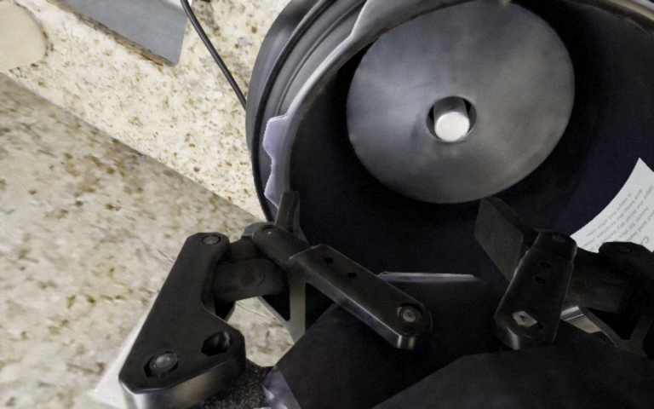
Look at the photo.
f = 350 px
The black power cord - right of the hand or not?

No.

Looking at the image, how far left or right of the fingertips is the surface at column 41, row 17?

Left: 33.2 centimeters.

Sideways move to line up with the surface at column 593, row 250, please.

Right: 13.1 centimeters.

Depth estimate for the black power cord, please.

33.0 centimeters.

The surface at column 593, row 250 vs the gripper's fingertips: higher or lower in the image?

Lower.

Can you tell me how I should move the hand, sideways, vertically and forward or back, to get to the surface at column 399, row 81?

Right: 2.7 centimeters, up: 4.7 centimeters, forward: 10.9 centimeters.

